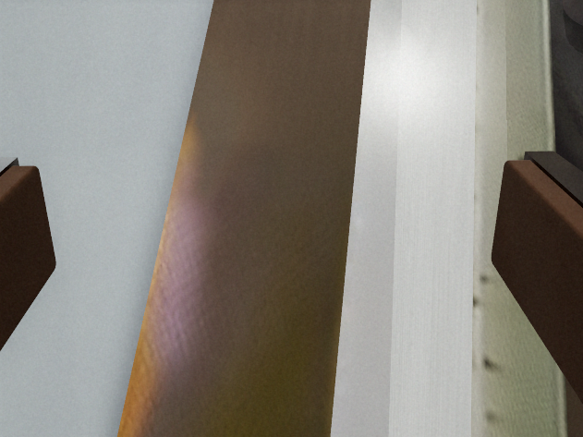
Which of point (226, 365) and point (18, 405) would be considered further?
point (18, 405)

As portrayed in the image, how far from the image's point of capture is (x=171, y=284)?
4.71 inches

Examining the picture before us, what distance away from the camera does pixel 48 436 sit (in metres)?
0.132

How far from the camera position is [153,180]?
15.7cm

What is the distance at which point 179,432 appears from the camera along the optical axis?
4.30 inches

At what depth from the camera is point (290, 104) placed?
0.447 feet

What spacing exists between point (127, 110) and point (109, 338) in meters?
0.060

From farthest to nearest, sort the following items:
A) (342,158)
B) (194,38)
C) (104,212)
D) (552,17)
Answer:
(552,17)
(194,38)
(104,212)
(342,158)

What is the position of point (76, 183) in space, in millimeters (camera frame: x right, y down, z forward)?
(-53, -9, 156)

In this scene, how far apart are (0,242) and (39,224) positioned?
11 mm

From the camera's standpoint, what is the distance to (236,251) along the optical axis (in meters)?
0.123

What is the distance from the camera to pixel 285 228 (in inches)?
4.92

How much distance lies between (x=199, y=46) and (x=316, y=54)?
0.150 feet

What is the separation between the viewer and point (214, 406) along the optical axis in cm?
11.1

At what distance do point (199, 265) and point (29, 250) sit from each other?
0.154 ft

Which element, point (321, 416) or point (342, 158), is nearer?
point (321, 416)

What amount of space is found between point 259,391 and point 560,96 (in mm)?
180

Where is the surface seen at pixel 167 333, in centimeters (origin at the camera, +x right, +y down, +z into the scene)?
(-2.3, 2.1, 11.6)

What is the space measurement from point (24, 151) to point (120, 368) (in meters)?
0.062

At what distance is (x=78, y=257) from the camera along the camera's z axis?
5.83 inches

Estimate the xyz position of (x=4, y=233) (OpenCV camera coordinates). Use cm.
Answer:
(-3.2, 0.2, 7.0)

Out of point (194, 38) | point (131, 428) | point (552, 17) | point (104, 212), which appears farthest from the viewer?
point (552, 17)

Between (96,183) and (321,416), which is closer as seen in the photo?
(321,416)
